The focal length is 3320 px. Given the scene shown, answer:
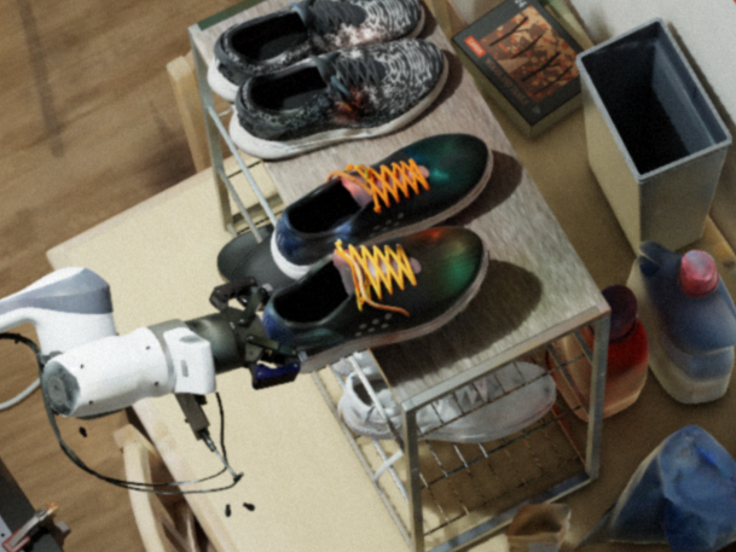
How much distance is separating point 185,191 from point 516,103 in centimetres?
52.0

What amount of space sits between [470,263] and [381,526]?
761 millimetres

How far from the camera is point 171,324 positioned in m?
4.058

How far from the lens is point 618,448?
15.928 feet

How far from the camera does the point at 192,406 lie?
13.491ft

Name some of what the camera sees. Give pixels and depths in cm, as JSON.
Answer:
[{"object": "metal shoe rack", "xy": [537, 269], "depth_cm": 428.2}, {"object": "rectangular bin", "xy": [643, 74], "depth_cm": 485.5}, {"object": "box", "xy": [505, 63], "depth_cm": 505.9}, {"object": "blue plastic bag", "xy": [707, 512], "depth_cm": 469.6}, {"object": "black sneaker", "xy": [355, 105], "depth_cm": 430.6}]

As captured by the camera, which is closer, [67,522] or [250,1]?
[250,1]

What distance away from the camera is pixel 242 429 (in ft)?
16.036

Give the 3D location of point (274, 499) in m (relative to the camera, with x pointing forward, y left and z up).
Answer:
(4.843, 0.136, -0.326)

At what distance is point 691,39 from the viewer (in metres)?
4.691

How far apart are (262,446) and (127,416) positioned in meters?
0.630

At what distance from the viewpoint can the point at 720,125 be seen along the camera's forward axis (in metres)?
4.658

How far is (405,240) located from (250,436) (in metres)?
0.788

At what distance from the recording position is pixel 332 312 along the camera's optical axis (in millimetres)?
4117

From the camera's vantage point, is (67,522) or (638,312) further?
(67,522)

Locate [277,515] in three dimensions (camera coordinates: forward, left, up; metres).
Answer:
(4.833, 0.132, -0.348)

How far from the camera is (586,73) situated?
15.460 feet

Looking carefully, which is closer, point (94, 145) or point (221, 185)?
point (221, 185)
